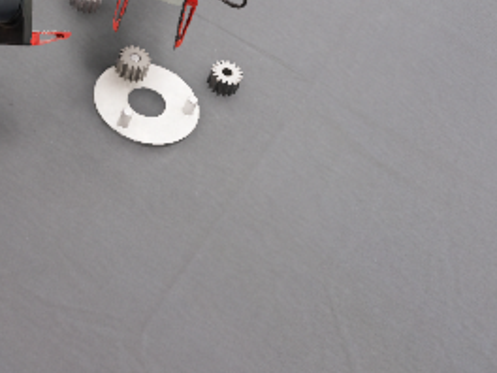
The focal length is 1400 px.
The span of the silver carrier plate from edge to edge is 0.4 feet.
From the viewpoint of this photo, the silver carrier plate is 5.8 feet away.
